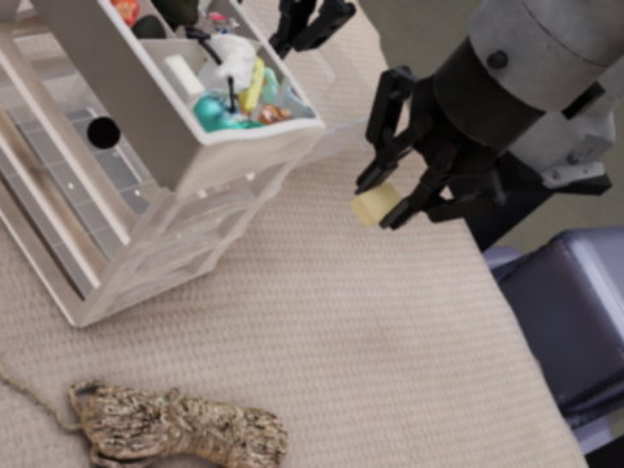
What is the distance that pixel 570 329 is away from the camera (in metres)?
1.11

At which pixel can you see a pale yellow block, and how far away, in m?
(382, 203), 0.676 m

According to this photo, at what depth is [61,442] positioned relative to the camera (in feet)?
2.10

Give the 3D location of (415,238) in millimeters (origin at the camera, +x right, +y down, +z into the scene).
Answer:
(118, 5, 985)

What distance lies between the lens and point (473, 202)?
0.62m

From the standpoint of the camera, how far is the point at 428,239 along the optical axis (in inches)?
39.20

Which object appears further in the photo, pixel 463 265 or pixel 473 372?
pixel 463 265

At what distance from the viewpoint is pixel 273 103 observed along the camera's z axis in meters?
0.66

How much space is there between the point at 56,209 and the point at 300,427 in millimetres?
279

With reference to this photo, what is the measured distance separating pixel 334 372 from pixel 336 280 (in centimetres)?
10.8

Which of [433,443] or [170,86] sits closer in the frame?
[170,86]

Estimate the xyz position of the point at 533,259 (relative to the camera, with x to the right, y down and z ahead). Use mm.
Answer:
(299, 34, 1157)

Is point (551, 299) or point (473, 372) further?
point (551, 299)

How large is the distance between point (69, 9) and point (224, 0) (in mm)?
147

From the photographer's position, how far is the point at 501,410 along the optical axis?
2.957 feet

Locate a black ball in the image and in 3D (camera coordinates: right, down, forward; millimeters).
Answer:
[102, 128], at (-169, -85, 698)

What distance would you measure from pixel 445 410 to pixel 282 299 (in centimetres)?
20.0

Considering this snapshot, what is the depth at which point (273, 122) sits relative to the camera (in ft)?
2.04

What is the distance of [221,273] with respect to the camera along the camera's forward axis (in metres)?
0.81
